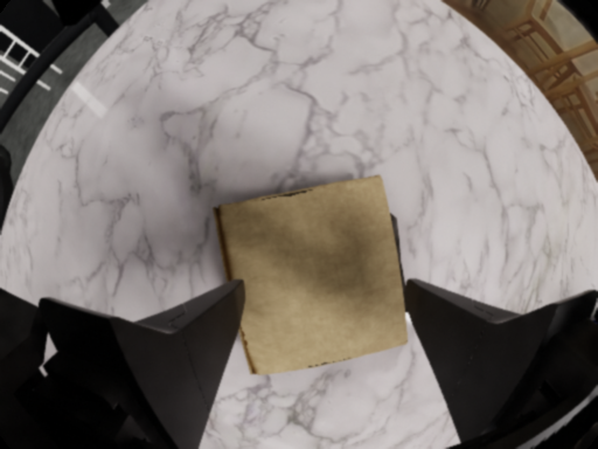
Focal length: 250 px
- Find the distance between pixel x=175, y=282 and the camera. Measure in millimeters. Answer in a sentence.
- The estimated depth of pixel x=175, y=282 from the camera is 174 millimeters.
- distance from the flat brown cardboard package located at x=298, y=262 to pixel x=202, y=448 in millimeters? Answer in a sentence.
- distance from the flat brown cardboard package located at x=298, y=262 to pixel x=202, y=448 is roughly 221 millimeters
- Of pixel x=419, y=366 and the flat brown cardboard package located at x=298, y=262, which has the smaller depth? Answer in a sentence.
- Between pixel x=419, y=366 and the flat brown cardboard package located at x=298, y=262, the one more in the foreground is the flat brown cardboard package located at x=298, y=262.
